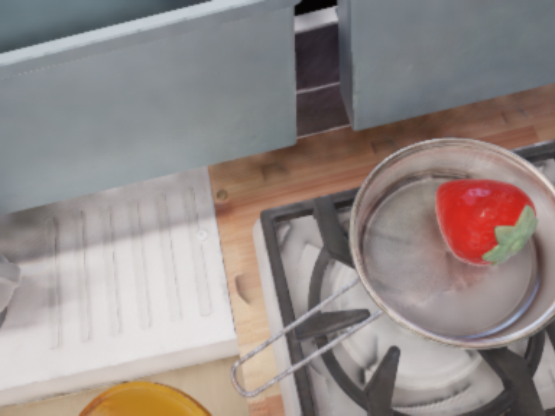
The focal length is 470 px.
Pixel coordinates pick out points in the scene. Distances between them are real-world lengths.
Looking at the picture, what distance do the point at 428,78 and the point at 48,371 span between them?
0.256 m

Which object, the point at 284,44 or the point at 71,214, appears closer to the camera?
the point at 284,44

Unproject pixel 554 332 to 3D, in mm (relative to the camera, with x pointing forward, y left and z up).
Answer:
(232, -135, -61)

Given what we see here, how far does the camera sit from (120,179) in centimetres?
24.1

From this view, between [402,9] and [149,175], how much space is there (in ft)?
0.482

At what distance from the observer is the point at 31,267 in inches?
11.38

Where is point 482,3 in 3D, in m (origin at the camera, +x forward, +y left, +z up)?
(0.168, -0.072, 0.073)

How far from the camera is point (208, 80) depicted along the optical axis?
0.175 m

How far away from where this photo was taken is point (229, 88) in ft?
0.602

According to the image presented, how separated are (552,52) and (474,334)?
133 mm

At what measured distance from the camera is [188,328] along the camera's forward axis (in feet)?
0.876

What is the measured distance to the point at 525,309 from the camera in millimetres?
220

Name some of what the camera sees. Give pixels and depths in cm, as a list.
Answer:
- silver metal pot (398, 218): 24.4 cm
- red strawberry (510, 218): 19.7 cm

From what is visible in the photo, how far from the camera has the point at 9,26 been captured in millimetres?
173

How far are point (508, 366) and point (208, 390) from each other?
210mm

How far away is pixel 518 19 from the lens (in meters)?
0.183

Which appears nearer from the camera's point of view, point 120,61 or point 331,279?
point 120,61
